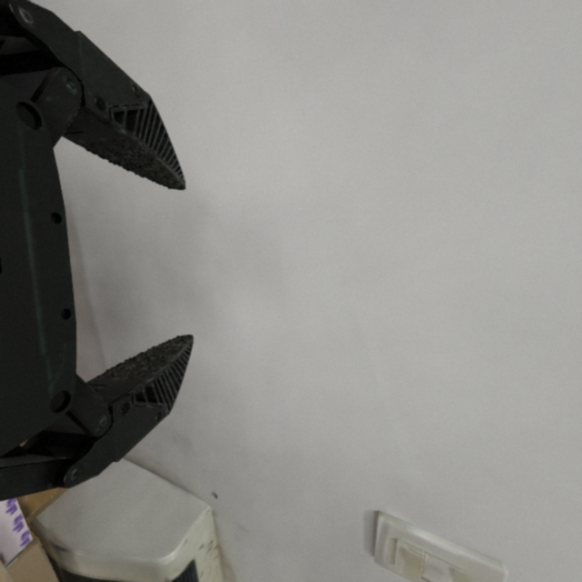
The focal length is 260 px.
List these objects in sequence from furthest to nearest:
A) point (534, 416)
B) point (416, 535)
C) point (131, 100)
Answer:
1. point (416, 535)
2. point (534, 416)
3. point (131, 100)

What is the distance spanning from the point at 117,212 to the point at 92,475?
0.370m

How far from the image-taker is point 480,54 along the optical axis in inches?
6.75

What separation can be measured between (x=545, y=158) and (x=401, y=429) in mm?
256

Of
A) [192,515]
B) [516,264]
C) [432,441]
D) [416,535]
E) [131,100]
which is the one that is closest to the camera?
[131,100]

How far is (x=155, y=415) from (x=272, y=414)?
9.53 inches

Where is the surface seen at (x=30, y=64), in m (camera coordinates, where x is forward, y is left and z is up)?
(0.082, 0.083, 0.072)

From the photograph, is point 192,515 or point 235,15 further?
point 192,515

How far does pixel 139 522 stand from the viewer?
0.437 metres

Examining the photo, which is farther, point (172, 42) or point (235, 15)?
point (172, 42)

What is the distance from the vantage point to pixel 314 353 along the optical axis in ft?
0.945

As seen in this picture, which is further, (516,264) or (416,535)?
(416,535)

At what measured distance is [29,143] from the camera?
59 millimetres

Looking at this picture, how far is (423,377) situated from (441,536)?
0.626 feet

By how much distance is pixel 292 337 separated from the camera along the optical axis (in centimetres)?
29.5

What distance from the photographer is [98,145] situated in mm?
115

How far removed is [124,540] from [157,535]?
5.1 centimetres

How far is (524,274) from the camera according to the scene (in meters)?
0.192

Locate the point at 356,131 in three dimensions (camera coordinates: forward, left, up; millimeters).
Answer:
(214, -55, 132)

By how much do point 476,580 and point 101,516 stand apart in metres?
0.559

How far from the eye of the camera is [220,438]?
0.401 meters

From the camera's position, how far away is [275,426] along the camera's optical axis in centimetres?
34.4

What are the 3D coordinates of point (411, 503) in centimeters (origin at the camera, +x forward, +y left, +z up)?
(28.5, -13.3, -23.5)
